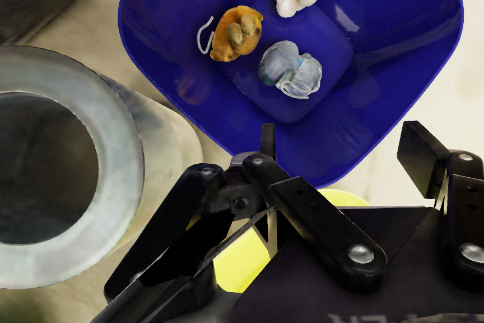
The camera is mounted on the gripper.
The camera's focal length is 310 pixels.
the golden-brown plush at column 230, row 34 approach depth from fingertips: 9.6 cm.
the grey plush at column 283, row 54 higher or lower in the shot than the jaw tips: Higher.
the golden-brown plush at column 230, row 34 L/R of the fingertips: Left.
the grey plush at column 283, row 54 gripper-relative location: Left: 2.5 cm, then up: 2.1 cm, then forward: 10.6 cm.
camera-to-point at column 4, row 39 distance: 23.7 cm.
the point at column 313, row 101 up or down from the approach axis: Down.
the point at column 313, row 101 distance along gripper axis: 12.9 cm.
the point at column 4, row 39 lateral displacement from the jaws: Left: 23.7 cm.
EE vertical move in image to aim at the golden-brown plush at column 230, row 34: Up.
